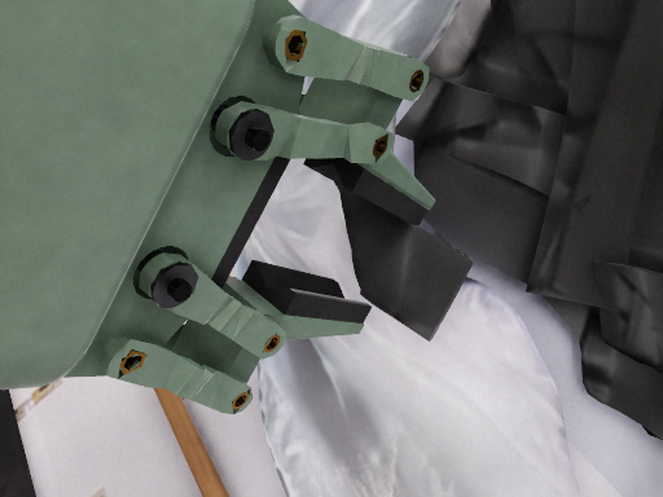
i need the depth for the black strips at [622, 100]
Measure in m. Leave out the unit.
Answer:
0.200
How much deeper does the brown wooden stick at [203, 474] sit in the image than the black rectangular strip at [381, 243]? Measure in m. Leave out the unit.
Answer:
0.053
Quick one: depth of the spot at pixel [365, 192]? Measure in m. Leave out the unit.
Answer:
0.151
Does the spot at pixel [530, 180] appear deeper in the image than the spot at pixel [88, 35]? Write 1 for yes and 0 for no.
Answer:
1
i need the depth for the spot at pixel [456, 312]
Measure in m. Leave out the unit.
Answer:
0.191
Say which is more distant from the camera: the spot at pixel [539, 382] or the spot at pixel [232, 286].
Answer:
spot at pixel [539, 382]
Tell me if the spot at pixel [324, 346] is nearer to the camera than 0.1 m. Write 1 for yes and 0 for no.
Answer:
0
